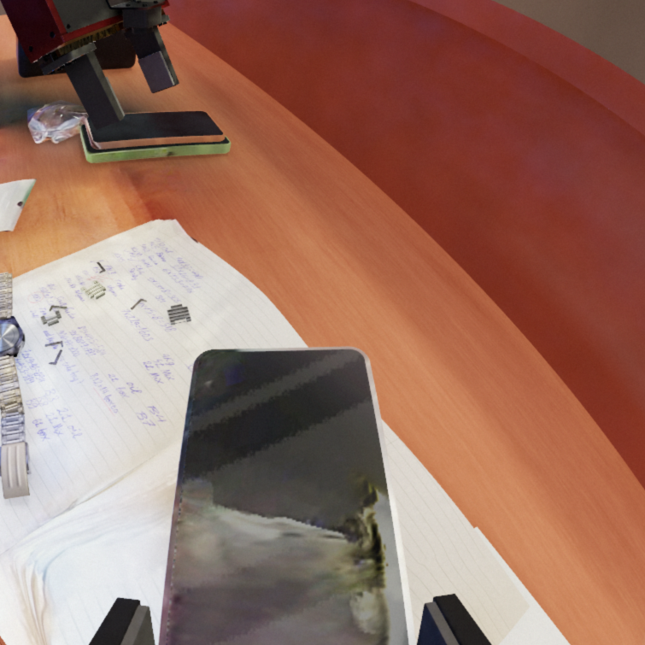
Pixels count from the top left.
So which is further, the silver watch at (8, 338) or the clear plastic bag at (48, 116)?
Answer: the clear plastic bag
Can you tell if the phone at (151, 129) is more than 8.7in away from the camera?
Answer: yes
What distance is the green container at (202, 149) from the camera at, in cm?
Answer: 46.4cm
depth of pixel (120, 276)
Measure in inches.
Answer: 12.1in
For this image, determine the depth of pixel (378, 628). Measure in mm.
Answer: 115mm
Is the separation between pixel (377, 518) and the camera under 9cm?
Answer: no
